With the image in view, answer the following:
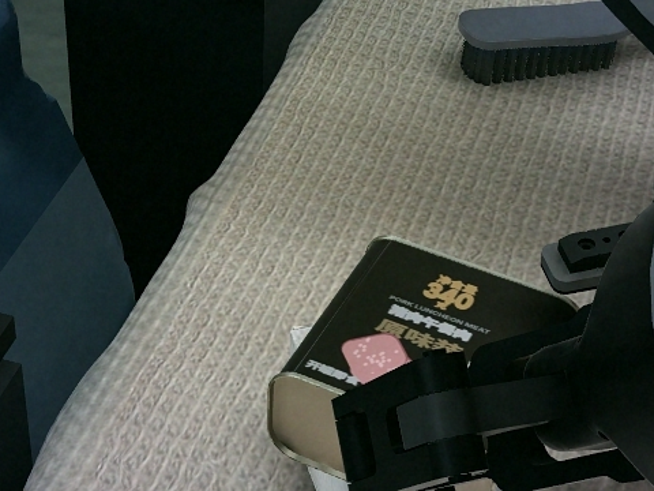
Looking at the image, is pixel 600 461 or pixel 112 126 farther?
pixel 112 126

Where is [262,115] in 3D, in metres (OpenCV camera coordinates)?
(-0.037, -0.074, 0.907)

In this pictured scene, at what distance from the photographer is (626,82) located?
95.0 cm

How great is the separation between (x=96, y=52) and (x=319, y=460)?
1.757 feet

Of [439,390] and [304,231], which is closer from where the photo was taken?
[439,390]

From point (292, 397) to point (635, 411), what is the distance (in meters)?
0.318

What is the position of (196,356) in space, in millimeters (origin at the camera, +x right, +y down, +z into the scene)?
(-61, 52, 751)

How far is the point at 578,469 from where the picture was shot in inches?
13.65

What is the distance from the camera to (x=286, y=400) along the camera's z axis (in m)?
0.606

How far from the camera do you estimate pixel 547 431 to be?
0.327 metres

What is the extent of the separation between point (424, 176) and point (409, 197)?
0.068 feet

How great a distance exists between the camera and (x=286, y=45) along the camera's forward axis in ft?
3.610

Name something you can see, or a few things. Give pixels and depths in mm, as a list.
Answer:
- grey brush (597, 27): 943 mm

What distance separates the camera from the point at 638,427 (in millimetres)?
297

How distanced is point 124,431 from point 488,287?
0.184 meters

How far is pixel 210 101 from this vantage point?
1.082 meters

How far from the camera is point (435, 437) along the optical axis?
12.49 inches

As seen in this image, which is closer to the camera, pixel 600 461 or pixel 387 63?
pixel 600 461
